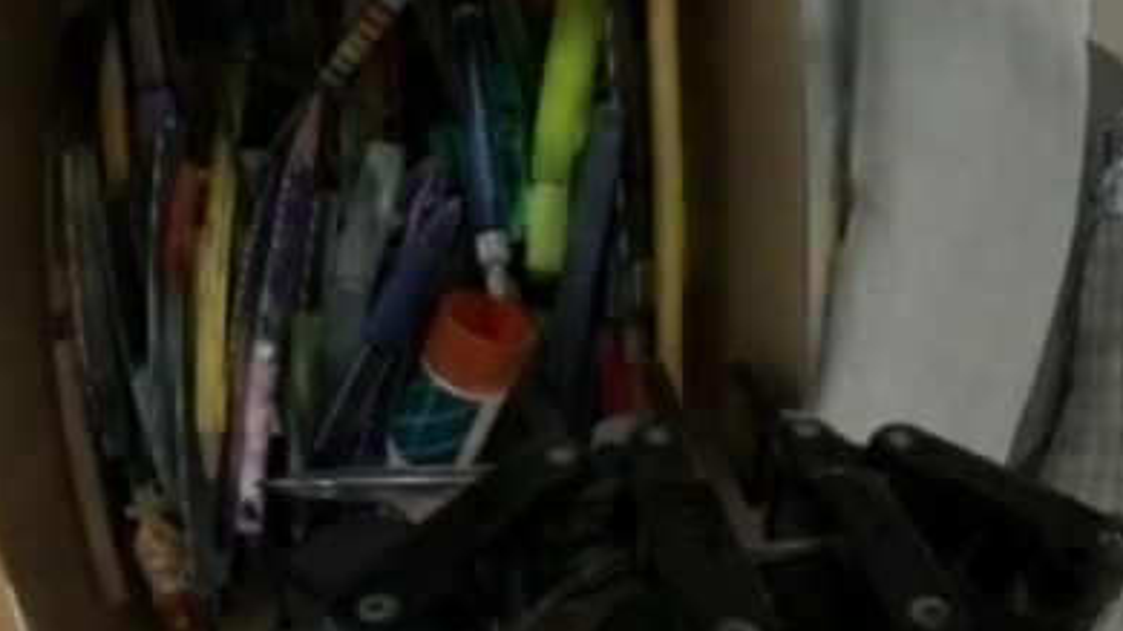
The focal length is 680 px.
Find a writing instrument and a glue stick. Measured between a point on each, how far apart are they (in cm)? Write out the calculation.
Writing instrument: at (335, 485), depth ≈ 17.2 cm
Glue stick: at (436, 430), depth ≈ 18.1 cm
Gap across the image ≈ 3.1 cm
Depth gap = 18.1 − 17.2 = 0.9 cm
Distance = √(gap across the image² + depth gap²) = √(3.1² + 0.9²) = 3.2 cm
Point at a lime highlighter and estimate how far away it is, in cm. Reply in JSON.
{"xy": [562, 67], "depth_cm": 17.8}
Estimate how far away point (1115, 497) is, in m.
0.81
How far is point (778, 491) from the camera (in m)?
0.13
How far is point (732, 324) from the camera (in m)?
0.19
